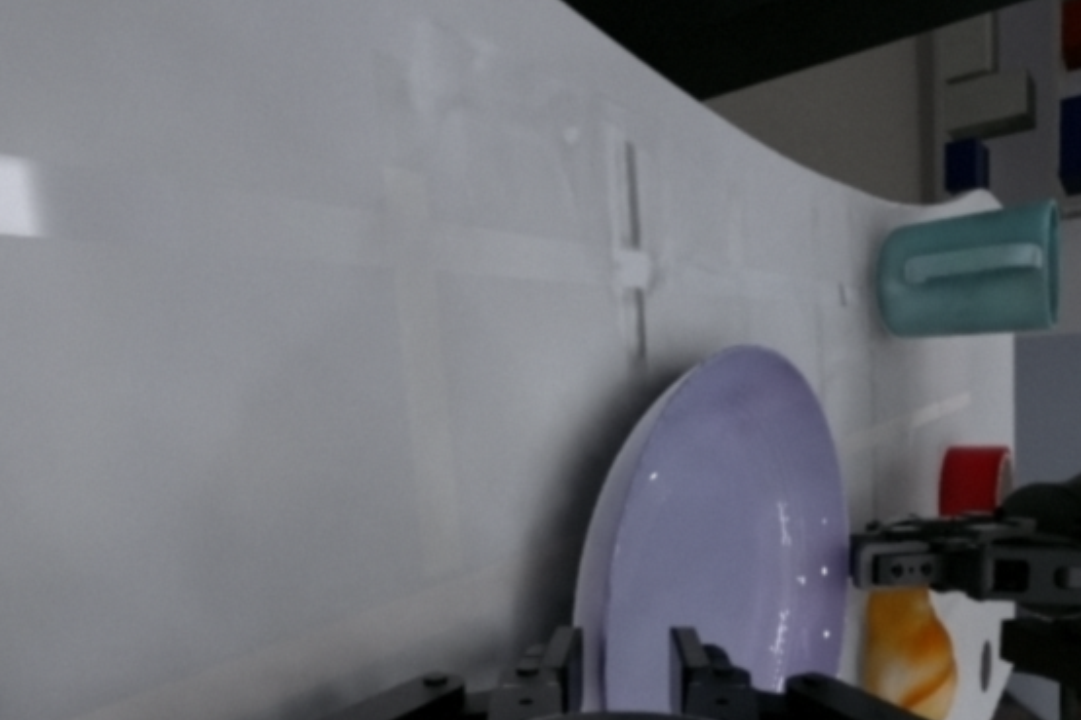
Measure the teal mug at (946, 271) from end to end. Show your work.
Actual span ≈ 12.2 cm
Endpoints: (874, 276), (1061, 264)
Span in pixels = √((1061 - 874)² + (276 - 264)²) = 187 px
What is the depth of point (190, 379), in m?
0.139
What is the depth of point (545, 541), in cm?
22.2
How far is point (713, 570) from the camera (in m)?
0.298
